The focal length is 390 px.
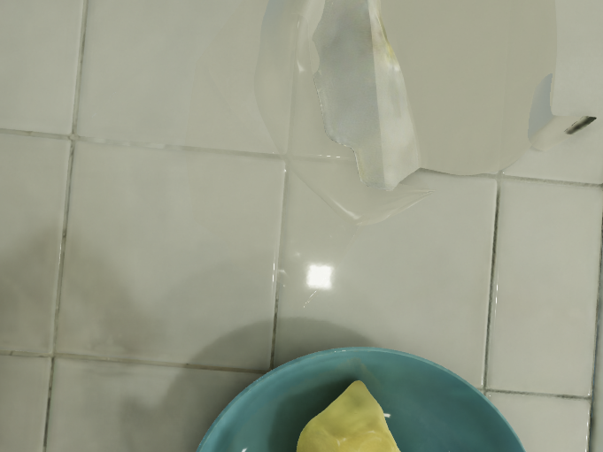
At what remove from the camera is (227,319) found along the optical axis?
195 millimetres

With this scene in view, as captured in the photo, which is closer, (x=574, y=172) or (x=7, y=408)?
(x=7, y=408)

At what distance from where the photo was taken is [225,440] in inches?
6.71

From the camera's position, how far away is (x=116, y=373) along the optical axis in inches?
6.99

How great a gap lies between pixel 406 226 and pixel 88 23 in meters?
0.20

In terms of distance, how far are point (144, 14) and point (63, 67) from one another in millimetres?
50

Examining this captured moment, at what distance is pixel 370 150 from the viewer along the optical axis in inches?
8.27

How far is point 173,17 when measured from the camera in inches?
7.64

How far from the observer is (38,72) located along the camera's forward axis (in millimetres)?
172

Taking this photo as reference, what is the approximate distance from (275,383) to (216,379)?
35 mm

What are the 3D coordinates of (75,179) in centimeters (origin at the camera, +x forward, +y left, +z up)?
(17.6, 11.6, 2.4)

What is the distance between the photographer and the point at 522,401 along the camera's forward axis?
239 mm

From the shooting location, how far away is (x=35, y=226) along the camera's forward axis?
6.64 inches

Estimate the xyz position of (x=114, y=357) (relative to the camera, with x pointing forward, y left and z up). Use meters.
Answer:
(0.178, 0.096, -0.067)

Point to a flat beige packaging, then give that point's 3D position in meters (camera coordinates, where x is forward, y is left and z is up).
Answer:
(483, 25), at (0.240, -0.086, 0.104)
